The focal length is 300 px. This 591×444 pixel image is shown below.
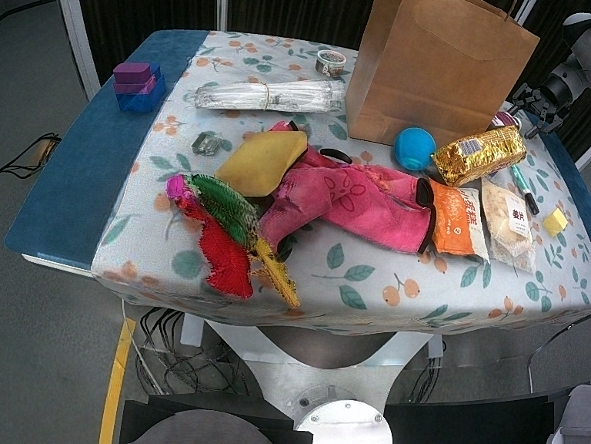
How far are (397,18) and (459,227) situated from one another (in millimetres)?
268

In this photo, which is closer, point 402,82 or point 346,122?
point 402,82

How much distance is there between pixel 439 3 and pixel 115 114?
1.619 feet

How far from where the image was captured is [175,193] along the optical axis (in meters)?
0.279

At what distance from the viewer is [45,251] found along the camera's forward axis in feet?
0.918

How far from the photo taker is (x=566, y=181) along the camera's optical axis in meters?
0.532

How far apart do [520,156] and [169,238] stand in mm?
515

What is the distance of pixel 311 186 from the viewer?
0.307m

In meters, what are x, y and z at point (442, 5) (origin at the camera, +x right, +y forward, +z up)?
(0.168, 0.254, 0.247)

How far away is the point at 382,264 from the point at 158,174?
301 millimetres

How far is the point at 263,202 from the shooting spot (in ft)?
1.184

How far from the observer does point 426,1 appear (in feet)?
0.831

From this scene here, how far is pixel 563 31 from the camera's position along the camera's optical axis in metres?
0.365

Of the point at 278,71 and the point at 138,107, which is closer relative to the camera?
the point at 138,107

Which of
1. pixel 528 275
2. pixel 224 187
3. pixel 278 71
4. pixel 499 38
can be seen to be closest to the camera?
pixel 224 187

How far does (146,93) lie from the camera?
1.279ft

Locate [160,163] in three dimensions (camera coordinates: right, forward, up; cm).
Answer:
(-18.1, 37.1, 7.9)

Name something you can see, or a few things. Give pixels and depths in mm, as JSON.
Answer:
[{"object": "purple block", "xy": [141, 75], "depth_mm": 364}, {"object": "colourful feather toy", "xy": [218, 238], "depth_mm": 248}, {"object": "pink cloth", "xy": [316, 186], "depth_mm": 311}, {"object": "gold snack pack", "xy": [504, 145], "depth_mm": 365}, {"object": "clear snack bag", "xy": [517, 252], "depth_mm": 349}]
